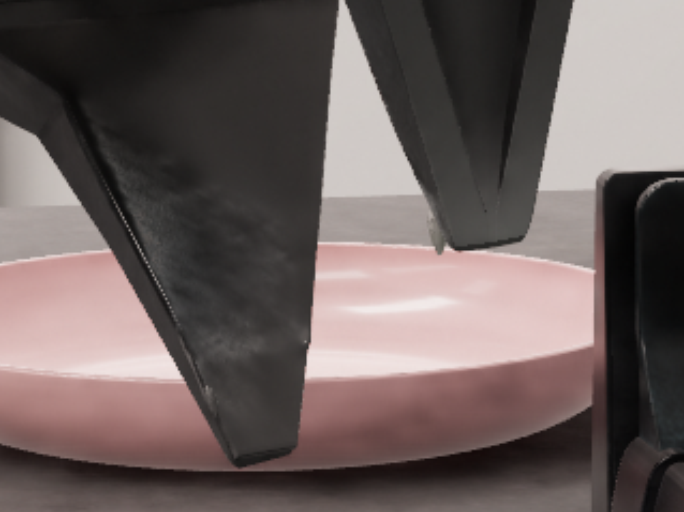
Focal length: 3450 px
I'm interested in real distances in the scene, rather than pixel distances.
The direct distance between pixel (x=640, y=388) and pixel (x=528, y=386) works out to 63 mm.
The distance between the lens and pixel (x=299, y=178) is 478 mm.
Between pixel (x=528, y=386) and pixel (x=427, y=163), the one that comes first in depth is pixel (x=427, y=163).
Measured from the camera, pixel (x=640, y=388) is 733 mm away.
